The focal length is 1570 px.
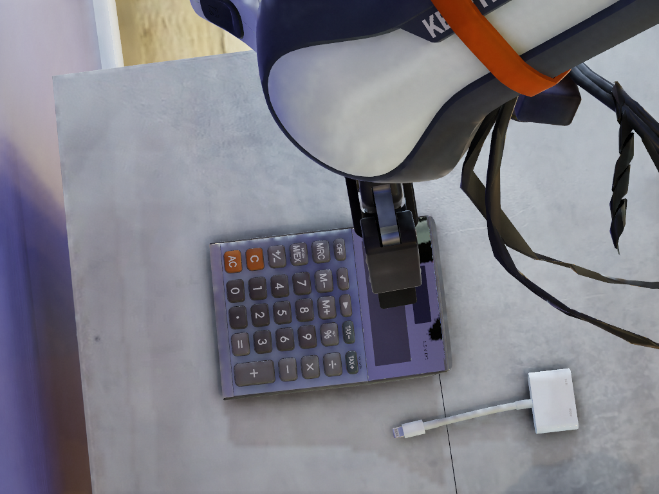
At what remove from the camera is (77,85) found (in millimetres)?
1027

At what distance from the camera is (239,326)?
97.8cm

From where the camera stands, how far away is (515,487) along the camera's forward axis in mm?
968

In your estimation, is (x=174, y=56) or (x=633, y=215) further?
(x=174, y=56)

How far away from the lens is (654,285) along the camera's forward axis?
2.227ft

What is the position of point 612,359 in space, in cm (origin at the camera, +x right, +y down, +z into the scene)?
(17.7, 7.0, 98.4)

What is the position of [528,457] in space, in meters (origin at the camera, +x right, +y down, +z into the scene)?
(0.123, 0.130, 0.971)

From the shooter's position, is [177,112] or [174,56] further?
[174,56]

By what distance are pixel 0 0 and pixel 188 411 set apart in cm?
33.6

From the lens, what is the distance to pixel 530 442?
97.3cm

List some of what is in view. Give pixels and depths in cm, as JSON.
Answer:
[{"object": "white cable adapter", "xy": [551, 417], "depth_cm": 96.7}]

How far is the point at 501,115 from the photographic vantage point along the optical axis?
59.5 centimetres

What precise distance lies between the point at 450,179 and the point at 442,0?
476 mm

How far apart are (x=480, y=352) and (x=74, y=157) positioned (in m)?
0.289

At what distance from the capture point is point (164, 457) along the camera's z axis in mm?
974

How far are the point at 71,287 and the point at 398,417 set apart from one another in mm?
358

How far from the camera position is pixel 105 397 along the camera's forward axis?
0.983 m

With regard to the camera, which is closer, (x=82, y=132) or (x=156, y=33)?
(x=82, y=132)
